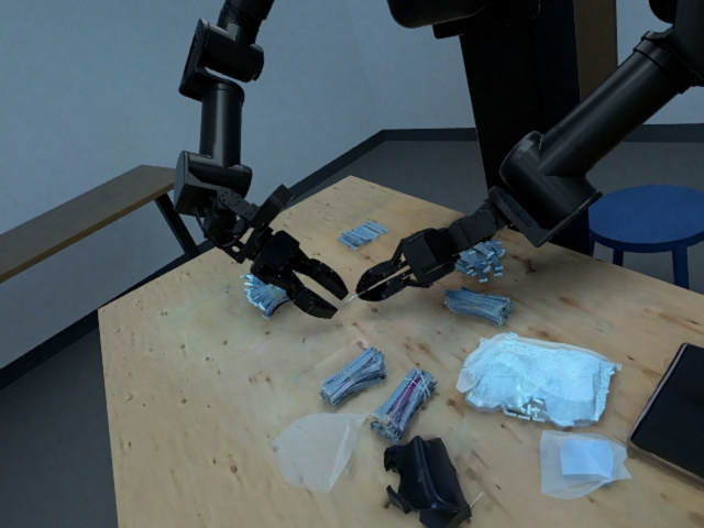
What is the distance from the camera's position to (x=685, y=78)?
525 mm

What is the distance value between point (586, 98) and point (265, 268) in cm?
54.2

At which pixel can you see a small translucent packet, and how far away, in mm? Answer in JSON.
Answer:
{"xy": [572, 457], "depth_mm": 491}

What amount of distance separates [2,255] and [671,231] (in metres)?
2.452

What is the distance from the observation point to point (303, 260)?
0.831 m

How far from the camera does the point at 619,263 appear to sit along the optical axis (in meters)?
1.618

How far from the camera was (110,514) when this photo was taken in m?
1.607

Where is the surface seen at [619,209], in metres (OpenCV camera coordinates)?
(0.778, -0.158, 1.365)

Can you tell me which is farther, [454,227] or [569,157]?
[454,227]

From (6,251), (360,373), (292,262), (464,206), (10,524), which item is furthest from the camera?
(464,206)

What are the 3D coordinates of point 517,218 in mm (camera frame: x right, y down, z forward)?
(220, -61, 626)

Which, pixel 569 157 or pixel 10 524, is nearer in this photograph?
pixel 569 157

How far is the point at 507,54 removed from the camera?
828 millimetres

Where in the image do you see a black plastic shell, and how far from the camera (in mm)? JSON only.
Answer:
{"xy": [428, 463], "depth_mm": 540}

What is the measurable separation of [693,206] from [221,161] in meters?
1.235

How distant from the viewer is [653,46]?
0.528m

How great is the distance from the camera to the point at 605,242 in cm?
128.8

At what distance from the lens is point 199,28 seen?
85.1 centimetres

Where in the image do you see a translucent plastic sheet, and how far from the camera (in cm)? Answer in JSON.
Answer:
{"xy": [304, 449], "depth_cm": 61.3}

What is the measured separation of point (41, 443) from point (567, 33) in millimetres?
2437
